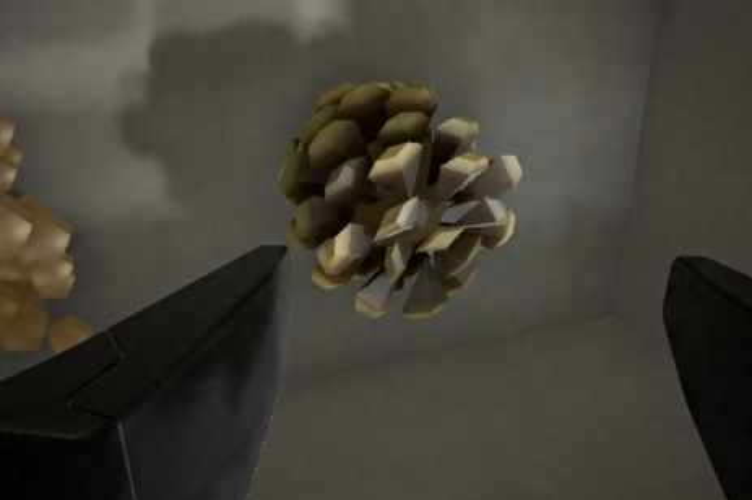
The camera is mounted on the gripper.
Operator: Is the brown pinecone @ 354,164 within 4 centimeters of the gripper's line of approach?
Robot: yes
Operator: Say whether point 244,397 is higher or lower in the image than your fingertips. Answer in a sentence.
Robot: Point 244,397 is lower in the image.
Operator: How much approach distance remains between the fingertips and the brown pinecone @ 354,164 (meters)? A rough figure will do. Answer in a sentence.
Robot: The approach depth from the fingertips to the brown pinecone @ 354,164 is about 0.03 meters.
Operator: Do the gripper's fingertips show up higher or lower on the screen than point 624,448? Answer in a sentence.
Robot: The gripper's fingertips are higher in the picture.
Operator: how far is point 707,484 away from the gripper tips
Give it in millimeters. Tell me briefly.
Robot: Point 707,484 sits 87 millimeters from the gripper's fingertips.
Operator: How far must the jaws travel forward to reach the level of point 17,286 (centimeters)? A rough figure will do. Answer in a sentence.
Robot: Measured along the approach axis, the fingertips are short of point 17,286 by 3 centimeters.
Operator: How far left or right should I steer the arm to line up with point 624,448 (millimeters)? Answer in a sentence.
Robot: Compared with the fingertips, point 624,448 sits off to the side by 39 millimeters to the right.
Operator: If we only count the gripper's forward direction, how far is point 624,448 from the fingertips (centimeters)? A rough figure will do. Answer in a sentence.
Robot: Measured along the approach axis, the fingertips are short of point 624,448 by 4 centimeters.
